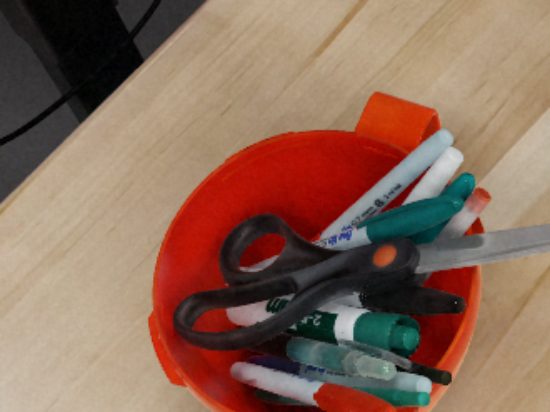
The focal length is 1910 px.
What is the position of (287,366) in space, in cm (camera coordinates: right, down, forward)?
(0.5, 6.9, 82.8)

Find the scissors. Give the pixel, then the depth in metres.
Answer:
(355, 267), 0.792 metres

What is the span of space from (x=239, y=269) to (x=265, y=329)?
45 millimetres

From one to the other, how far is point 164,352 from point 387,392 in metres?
0.104

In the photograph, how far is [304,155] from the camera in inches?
33.14

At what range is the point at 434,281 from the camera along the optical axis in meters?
0.866

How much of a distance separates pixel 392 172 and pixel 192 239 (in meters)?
0.096

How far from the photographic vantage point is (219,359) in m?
0.857

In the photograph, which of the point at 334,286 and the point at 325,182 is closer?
the point at 334,286

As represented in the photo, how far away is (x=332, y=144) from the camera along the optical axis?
0.834 m

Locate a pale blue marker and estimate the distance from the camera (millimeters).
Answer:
[430,147], 789 millimeters

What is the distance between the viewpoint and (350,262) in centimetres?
79.5

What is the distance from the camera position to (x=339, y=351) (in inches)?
30.84

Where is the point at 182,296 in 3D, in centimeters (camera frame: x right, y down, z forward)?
(-4.0, 3.9, 83.7)

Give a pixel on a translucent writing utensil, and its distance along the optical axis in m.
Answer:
[355, 356], 0.773 m

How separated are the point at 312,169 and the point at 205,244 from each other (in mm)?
58

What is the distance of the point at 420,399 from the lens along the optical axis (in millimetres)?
732

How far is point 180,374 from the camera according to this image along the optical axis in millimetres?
789

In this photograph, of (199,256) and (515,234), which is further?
(199,256)
